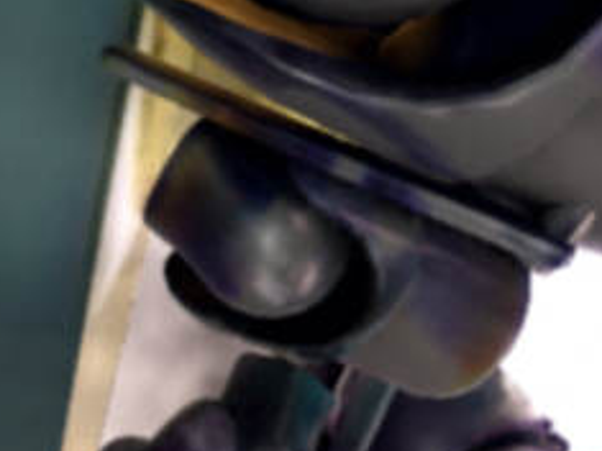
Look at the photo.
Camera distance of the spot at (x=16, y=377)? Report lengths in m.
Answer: 0.404
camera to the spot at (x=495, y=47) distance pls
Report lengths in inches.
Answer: 9.0
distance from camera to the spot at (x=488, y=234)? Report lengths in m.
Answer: 0.242
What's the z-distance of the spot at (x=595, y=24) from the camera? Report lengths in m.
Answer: 0.195
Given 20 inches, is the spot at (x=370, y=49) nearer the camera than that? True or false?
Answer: true
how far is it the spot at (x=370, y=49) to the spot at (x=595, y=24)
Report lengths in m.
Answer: 0.078
